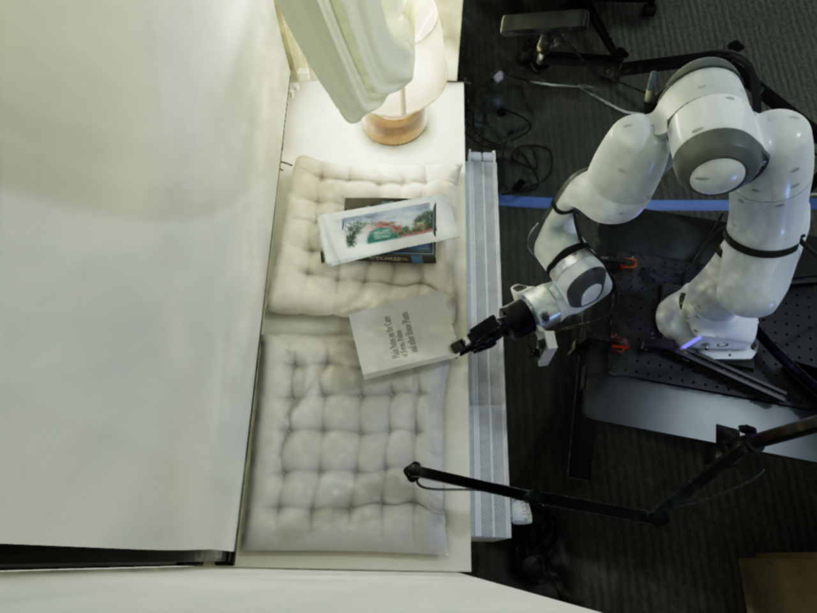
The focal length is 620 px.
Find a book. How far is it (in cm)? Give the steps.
Position in the image: (388, 335)
Endpoints: (356, 346), (451, 322)
Apparent size = √((451 - 356)² + (346 - 322)²) = 98 px
Real size ≈ 20.3 cm
Distance = focal length × real size / apparent size = 620 × 20.3 / 98 = 128.4 cm
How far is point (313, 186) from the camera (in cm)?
149.1
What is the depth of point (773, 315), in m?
1.406
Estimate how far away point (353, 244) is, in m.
1.386
